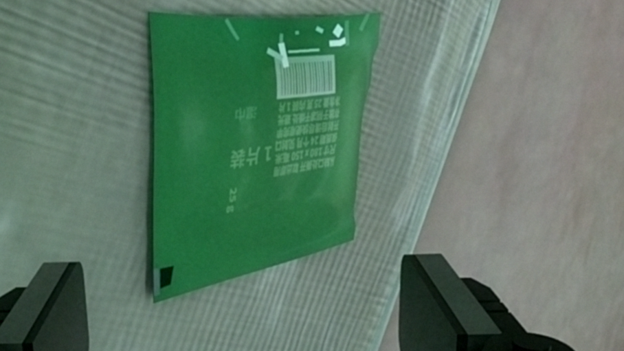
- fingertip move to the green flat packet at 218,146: Left 6 mm, then up 13 mm, then forward 86 mm.
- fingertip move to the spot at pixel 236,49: Left 1 mm, then up 41 mm, then forward 92 mm.
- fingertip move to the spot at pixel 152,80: Left 24 mm, then up 34 mm, then forward 76 mm.
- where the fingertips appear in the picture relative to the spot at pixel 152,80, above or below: Below.
